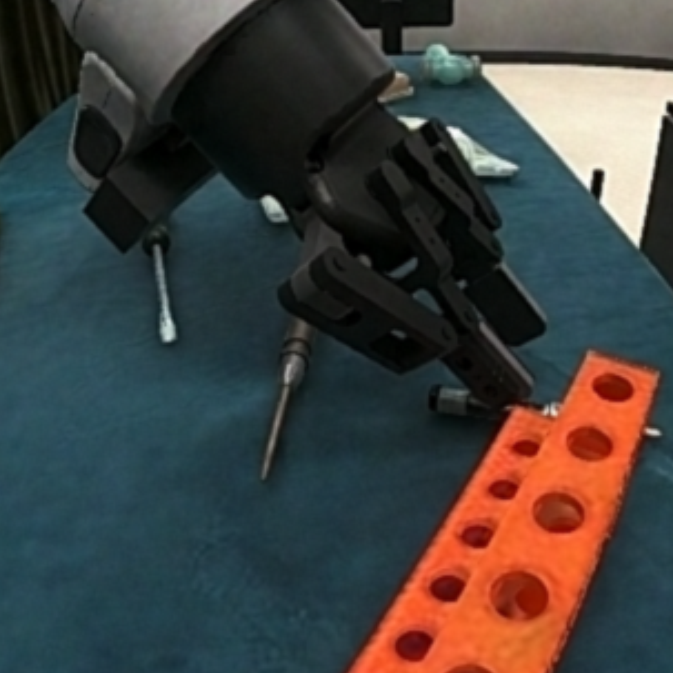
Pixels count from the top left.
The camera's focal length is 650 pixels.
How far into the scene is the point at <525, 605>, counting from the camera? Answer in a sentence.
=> Measured from the camera, the point at <525, 605> is 20.6 cm away.
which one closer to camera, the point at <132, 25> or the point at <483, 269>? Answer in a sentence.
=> Comparing how far the point at <132, 25> and the point at <483, 269> are from the camera, the nearer is the point at <132, 25>.
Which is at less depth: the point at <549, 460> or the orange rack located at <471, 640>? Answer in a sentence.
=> Of the point at <549, 460> and the orange rack located at <471, 640>, the shallower in depth is the orange rack located at <471, 640>.
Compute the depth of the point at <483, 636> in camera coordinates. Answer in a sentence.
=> The point at <483, 636> appears at a camera distance of 12.0 cm.
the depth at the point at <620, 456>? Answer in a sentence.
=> The camera sees the point at <620, 456> at a depth of 15.4 cm.
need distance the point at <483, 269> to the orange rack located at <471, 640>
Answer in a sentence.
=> The distance from the point at <483, 269> to the orange rack located at <471, 640> is 17.9 cm.
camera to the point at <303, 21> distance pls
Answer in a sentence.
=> Measured from the camera, the point at <303, 21> is 19.6 cm away.
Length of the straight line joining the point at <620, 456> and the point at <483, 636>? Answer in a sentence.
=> Taking depth into account, the point at <620, 456> and the point at <483, 636> are 6.4 cm apart.
